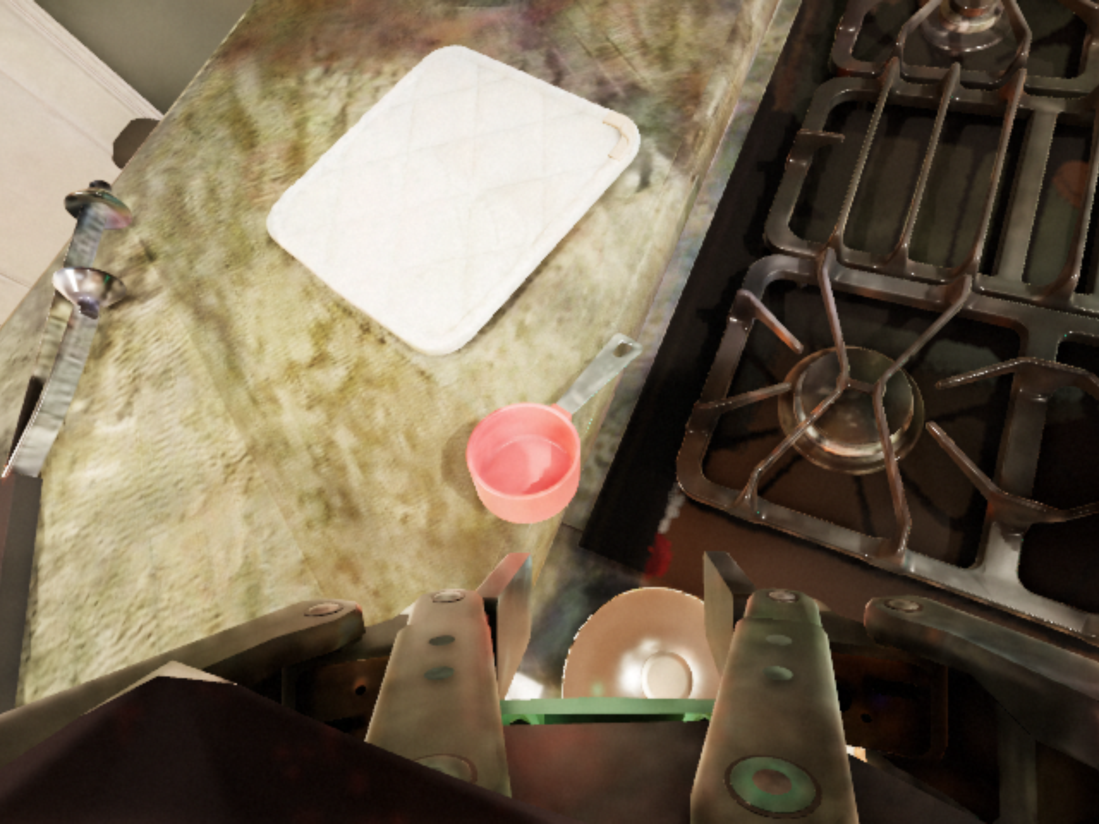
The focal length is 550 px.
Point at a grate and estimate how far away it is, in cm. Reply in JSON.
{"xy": [1003, 551], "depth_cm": 36.1}
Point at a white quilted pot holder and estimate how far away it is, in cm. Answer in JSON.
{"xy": [462, 241], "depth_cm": 34.7}
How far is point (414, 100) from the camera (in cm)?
40.5
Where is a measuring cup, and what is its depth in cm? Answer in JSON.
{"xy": [538, 452], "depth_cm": 29.0}
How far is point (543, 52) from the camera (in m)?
0.411
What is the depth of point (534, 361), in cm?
31.7
